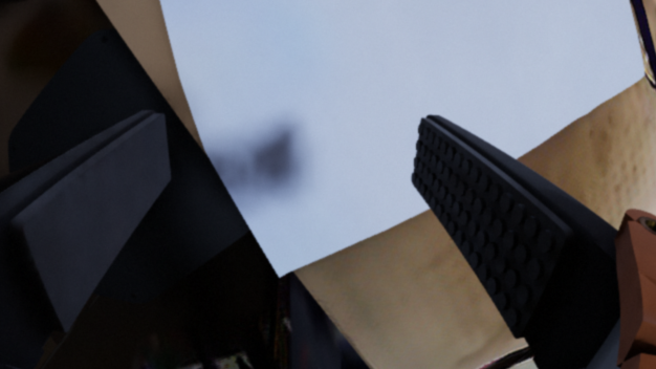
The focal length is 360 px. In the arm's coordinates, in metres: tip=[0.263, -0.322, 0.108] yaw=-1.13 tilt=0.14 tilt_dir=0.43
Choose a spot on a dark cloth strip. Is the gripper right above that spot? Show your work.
Dark cloth strip: pixel (644, 28)
Spot straight below the gripper: (288, 109)
Error right in the image ~ 0.340 m
Error up in the image ~ 0.113 m
Image right, in the arm's axes = (cos(yaw), sin(yaw)) = (cos(-1.13), sin(-1.13)) = (0.427, -0.904)
Image up, in the arm's axes = (-sin(yaw), cos(yaw)) = (0.904, 0.427)
Move = error right * image right + error up * image up = 0.340 * (0.427, -0.904) + 0.113 * (0.904, 0.427) = (0.247, -0.259) m
Target = tip + move = (0.263, -0.322) + (0.247, -0.259) = (0.510, -0.581) m
Distance to move = sqrt(0.247**2 + (-0.259)**2) = 0.358 m
Lined up (within 0.02 m)? 0.358 >= 0.02, so no
